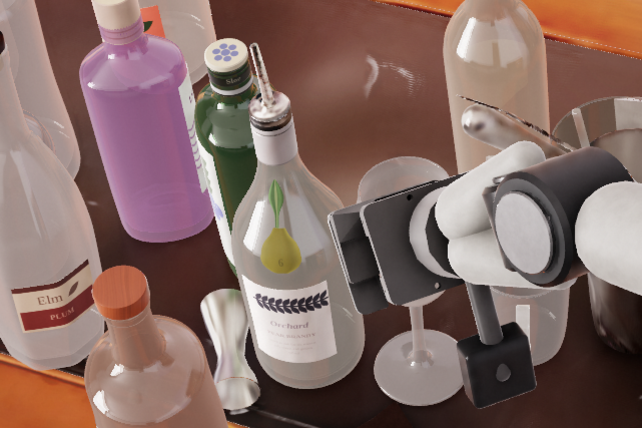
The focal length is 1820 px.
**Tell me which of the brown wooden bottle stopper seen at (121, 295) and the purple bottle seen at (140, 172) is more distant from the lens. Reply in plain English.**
The purple bottle is the farther one.

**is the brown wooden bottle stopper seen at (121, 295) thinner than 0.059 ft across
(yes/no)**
no

